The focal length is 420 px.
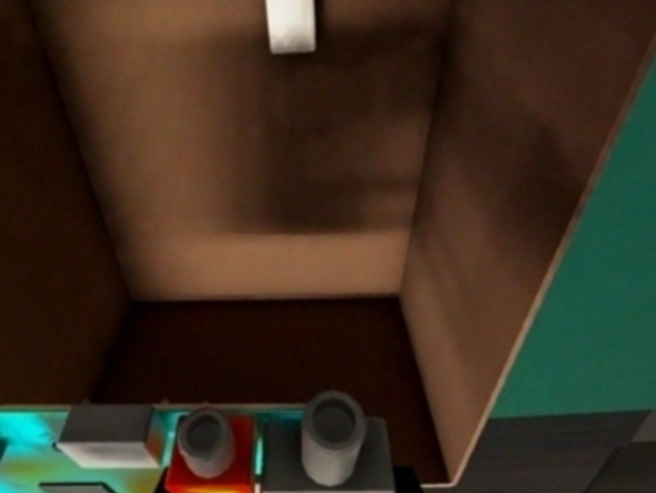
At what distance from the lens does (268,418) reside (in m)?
0.075

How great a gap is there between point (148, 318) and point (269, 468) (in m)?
0.214

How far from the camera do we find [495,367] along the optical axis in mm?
149

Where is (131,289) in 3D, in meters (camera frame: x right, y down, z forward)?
(-0.126, 0.027, 0.261)

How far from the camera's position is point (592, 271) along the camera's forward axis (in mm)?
282

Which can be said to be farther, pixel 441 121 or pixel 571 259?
pixel 571 259

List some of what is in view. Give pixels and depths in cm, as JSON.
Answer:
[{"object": "circuit board", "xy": [330, 465], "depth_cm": 6.1}]

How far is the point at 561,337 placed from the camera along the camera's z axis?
32.3 cm

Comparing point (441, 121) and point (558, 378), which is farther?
point (558, 378)

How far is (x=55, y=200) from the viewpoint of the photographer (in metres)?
0.180

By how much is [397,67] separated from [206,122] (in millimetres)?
92

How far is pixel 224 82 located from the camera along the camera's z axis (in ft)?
0.610

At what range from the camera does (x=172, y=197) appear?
22.2cm

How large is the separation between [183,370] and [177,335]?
0.085 feet

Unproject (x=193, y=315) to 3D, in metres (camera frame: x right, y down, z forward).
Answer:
(-0.085, 0.043, 0.261)

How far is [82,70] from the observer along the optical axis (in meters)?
0.177

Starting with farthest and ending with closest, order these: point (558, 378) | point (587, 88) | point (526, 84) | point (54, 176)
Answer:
point (558, 378)
point (54, 176)
point (526, 84)
point (587, 88)

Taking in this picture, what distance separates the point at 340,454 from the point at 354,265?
8.05 inches
